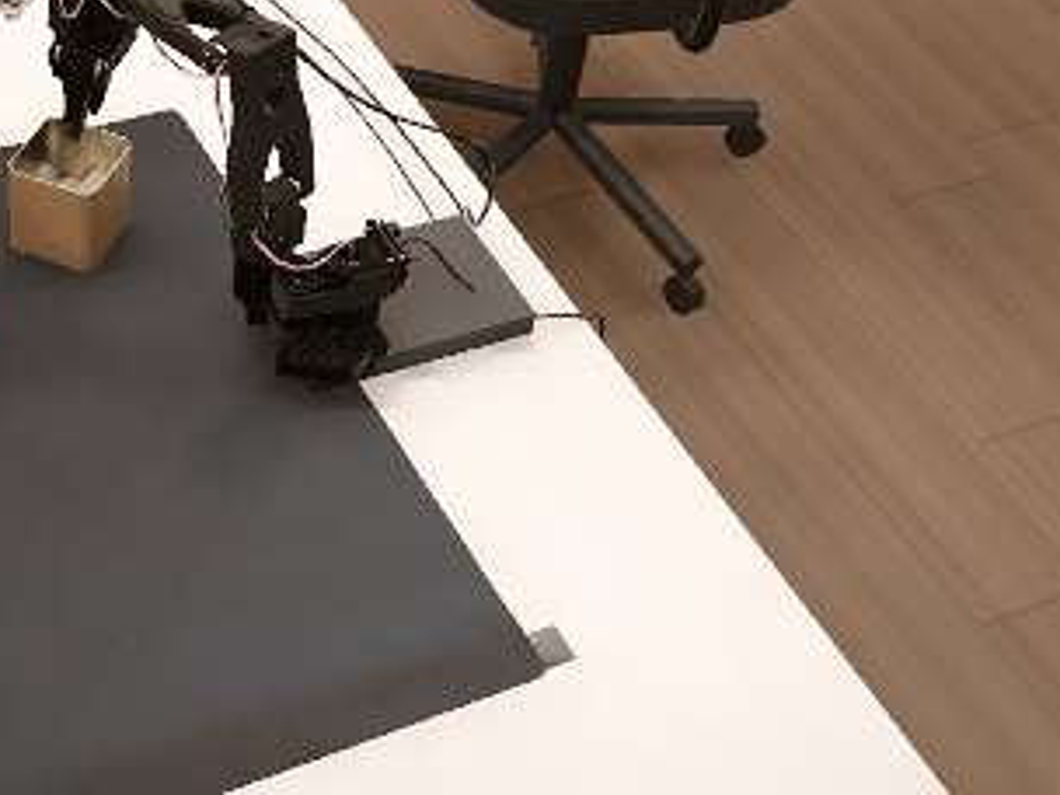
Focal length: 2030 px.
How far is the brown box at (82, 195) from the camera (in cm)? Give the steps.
Real span ≈ 9.4 cm
Opposite edges: (10, 195), (128, 195)
Apparent span = 128 − 10 = 118 px
Distance from the camera = focal length × real span / apparent span = 2030 × 9.4 / 118 = 161.7 cm
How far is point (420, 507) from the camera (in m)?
1.44
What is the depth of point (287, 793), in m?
1.27
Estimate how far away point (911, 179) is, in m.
2.95
